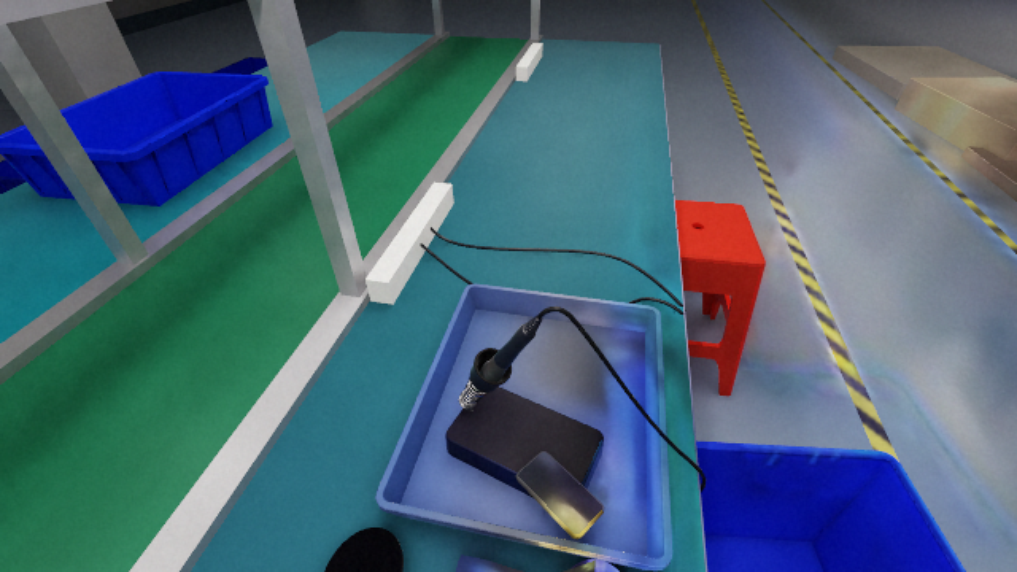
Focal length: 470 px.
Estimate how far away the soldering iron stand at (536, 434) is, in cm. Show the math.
Actual span ≈ 15.6 cm
Edge pixels: (460, 395), (597, 466)
Span in the image = √((597 − 460)² + (466 − 395)²) = 154 px
Depth = focal length × actual span ÷ span in the image = 470 × 15.6 ÷ 154 = 47.6 cm
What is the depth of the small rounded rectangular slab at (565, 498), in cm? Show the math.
Actual span ≈ 8.1 cm
Edge pixels: (529, 462), (592, 525)
Span in the image = √((592 − 529)² + (525 − 462)²) = 89 px
Depth = focal length × actual span ÷ span in the image = 470 × 8.1 ÷ 89 = 42.8 cm
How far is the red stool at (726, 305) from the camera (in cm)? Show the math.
Actual span ≈ 52.2 cm
Edge pixels: (717, 203), (734, 385)
Span in the image = √((734 − 717)² + (385 − 203)²) = 183 px
Depth = focal length × actual span ÷ span in the image = 470 × 52.2 ÷ 183 = 134.1 cm
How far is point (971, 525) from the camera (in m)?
1.109
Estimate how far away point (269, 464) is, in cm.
51.1
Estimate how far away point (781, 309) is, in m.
1.678
